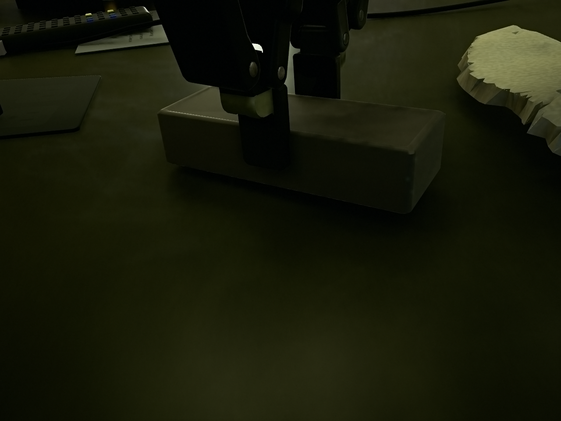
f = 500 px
What is the distance between the camera and the point at (51, 400)? Give it in millimeters. 147 mm
Which one is closer up, the point at (556, 24) or the gray block near (399, 144)? the gray block near (399, 144)
Compute the depth of the point at (407, 35) in camera coordinates. Give it in millimeters. 449 mm
For this photo, is the point at (462, 244) or the point at (0, 402) closer to the camera? the point at (0, 402)
